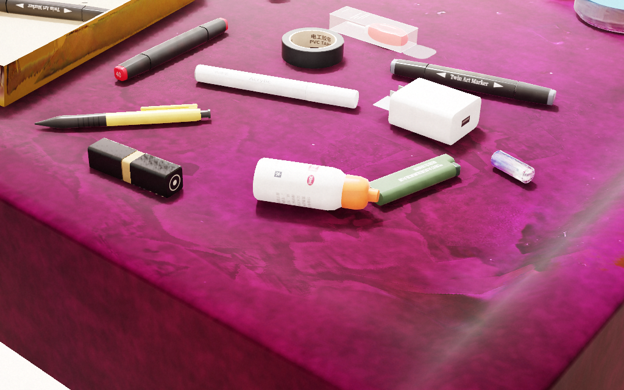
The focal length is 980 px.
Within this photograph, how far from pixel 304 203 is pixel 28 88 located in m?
0.298

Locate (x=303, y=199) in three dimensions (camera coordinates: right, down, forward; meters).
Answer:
(-0.006, 0.003, 0.679)

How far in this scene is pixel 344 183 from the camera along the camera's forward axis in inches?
26.58

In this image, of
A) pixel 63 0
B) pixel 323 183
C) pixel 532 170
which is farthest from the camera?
pixel 63 0

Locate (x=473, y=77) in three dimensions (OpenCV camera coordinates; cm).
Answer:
(14.1, -10.2, 85.3)

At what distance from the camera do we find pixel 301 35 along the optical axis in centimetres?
92.7

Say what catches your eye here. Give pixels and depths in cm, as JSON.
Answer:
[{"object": "white bottle", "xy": [299, 184], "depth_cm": 67.6}, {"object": "clear box", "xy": [400, 38], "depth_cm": 92.4}, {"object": "white charger", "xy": [430, 105], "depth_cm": 77.4}, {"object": "white paint marker", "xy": [290, 89], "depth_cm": 83.4}, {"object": "black marker", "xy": [491, 85], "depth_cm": 84.8}, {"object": "black tape roll", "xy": [294, 53], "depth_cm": 89.2}]

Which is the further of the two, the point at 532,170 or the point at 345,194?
the point at 532,170

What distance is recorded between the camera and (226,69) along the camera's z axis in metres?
0.853

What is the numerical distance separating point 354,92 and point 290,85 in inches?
2.23

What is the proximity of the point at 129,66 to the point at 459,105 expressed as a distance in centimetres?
29.2

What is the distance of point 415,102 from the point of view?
0.780 meters

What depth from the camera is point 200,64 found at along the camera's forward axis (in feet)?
2.824

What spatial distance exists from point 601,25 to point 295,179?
18.23 inches

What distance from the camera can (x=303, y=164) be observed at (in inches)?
26.99

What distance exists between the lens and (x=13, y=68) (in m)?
0.804

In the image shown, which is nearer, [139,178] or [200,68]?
[139,178]

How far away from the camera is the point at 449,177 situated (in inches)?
28.62
